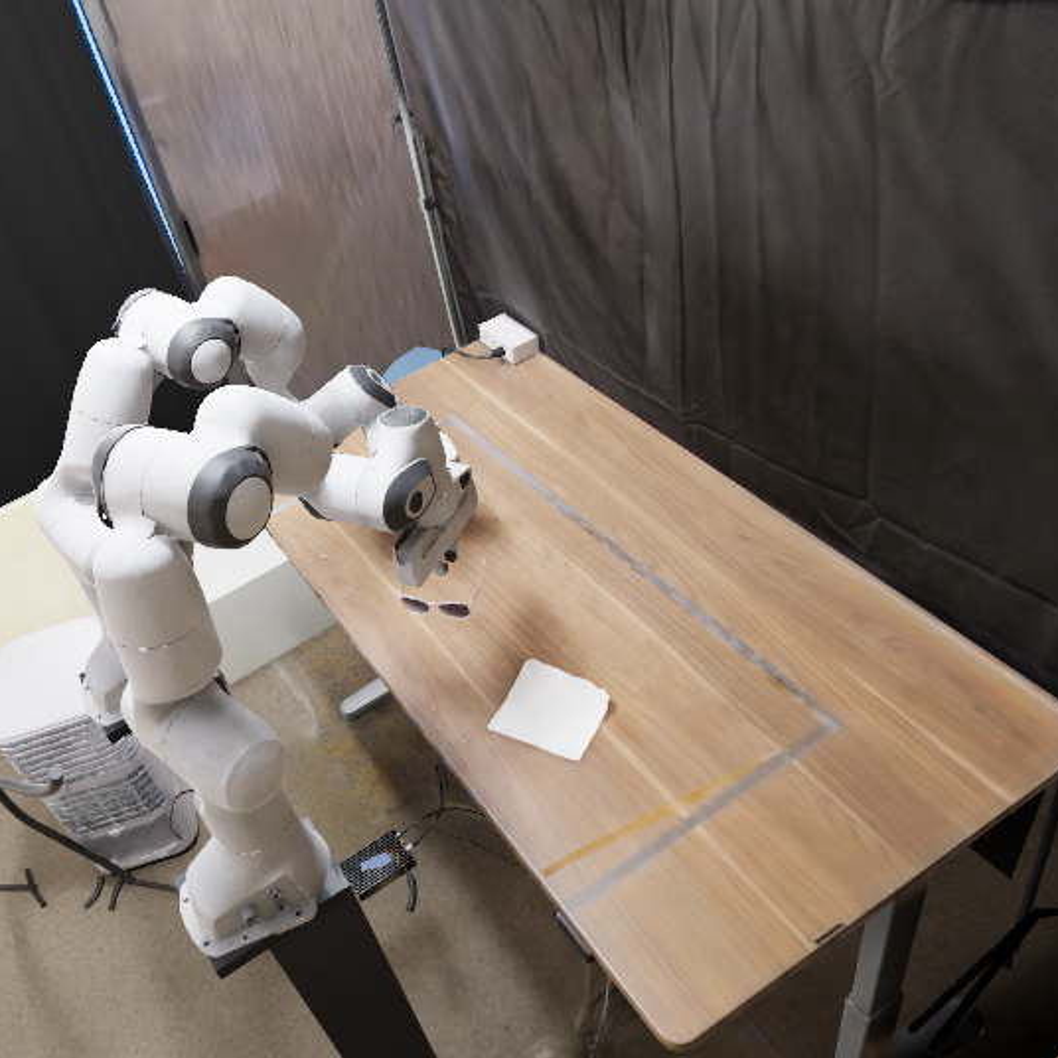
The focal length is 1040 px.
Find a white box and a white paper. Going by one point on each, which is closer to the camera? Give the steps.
White box: pixel (524, 340), depth ~ 227.7 cm
White paper: pixel (535, 707), depth ~ 162.5 cm
Depths: 162.5 < 227.7
Answer: white paper
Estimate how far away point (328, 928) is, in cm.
151.1
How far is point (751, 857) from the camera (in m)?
1.38
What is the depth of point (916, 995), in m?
2.03
